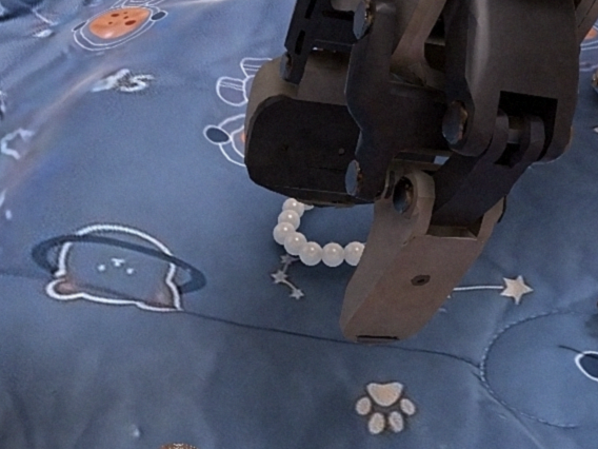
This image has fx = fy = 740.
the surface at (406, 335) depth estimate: 0.19 metres.
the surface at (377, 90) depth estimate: 0.15 metres.
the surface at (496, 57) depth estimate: 0.13 metres.
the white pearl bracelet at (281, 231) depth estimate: 0.32 metres.
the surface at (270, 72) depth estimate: 0.22 metres.
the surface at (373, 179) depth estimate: 0.16 metres.
